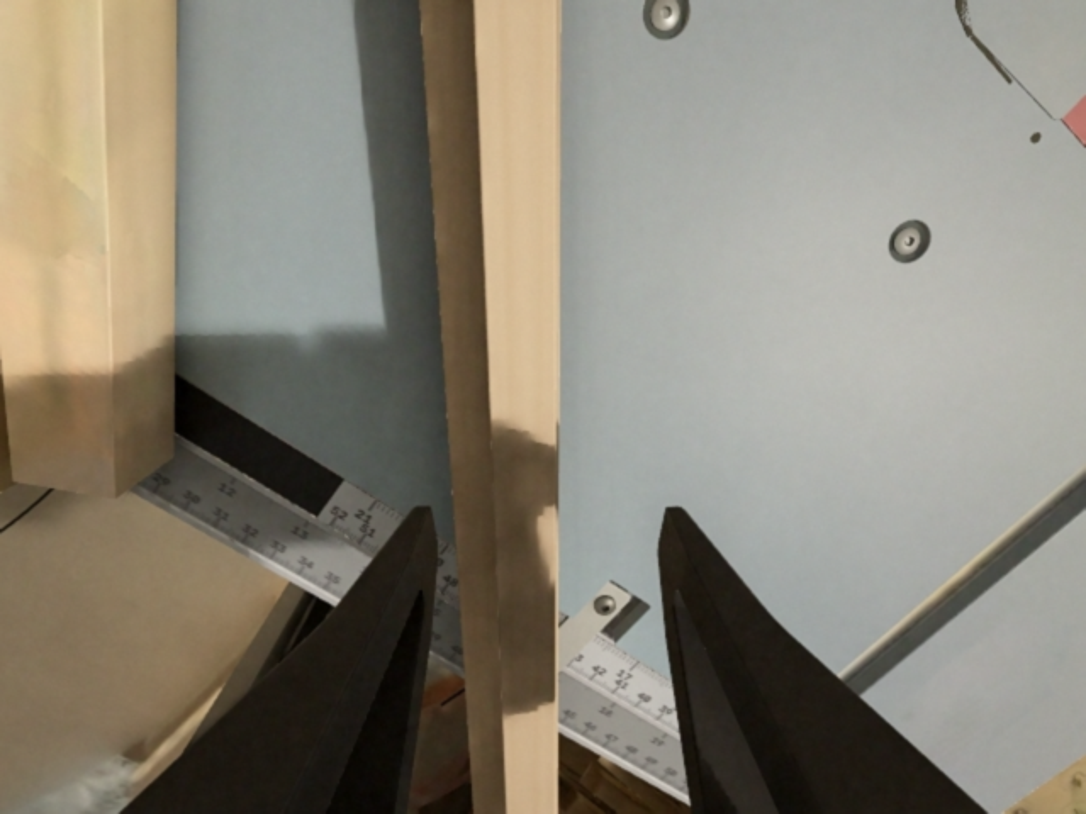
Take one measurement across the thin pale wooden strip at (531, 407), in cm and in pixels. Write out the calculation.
True span ≈ 1.3 cm
Edges: (488, 407), (556, 407)
Span in pixels = 556 − 488 = 68 px
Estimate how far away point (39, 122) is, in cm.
11.1
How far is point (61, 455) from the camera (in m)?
0.134
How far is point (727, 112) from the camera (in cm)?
13.5
